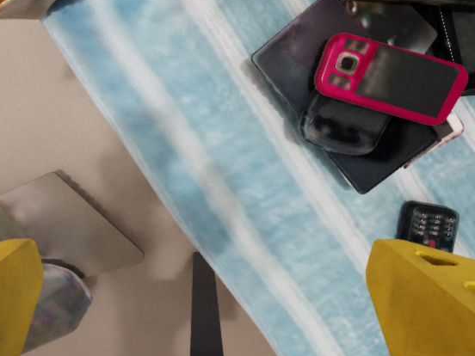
the white phone at (451,122) left-right offset from the fingertips = 21.5 centimeters to the right
left or right from the fingertips to the spot at pixel (363,352) = right
L/R of the pink phone at (394,81) w.r.t. gripper = right
sideways alignment to the spot at pixel (441,64) = 18.4 centimeters to the right
the white phone at (451,122) distance from lens = 32.0 centimeters
